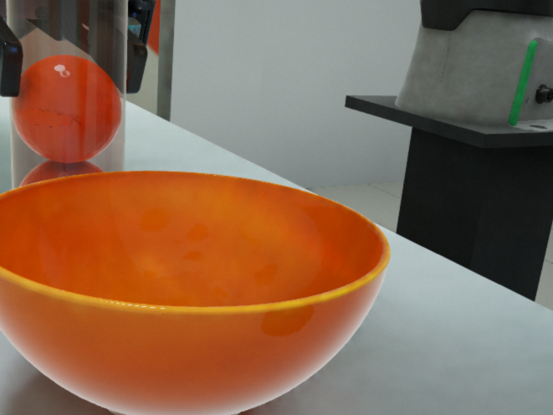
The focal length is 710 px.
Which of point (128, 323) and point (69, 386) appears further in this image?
point (69, 386)

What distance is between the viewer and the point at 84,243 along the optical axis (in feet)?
0.772

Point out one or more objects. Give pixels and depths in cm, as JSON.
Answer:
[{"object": "orange bowl", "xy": [77, 286], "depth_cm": 22.7}]

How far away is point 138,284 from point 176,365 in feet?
0.306

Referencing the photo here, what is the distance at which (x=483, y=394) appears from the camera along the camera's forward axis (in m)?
0.227

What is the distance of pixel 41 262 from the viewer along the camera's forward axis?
21.9 cm

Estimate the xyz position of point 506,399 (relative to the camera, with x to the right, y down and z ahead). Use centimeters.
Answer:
(7.3, 6.1, 22.5)

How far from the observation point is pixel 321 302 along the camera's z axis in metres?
0.158

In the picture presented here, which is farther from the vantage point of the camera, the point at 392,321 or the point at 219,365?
the point at 392,321

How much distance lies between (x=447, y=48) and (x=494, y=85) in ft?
0.177

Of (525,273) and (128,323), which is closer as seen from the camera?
(128,323)

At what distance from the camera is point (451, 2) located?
63.7 centimetres

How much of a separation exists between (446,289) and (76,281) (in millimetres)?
162

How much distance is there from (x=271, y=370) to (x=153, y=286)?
9.2 cm

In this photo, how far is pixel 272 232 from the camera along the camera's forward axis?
0.247 meters

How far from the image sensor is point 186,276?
24.7 centimetres

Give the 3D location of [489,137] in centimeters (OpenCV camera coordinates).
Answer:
(17.7, -5.8, 59.3)

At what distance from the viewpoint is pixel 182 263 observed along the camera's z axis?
9.79 inches
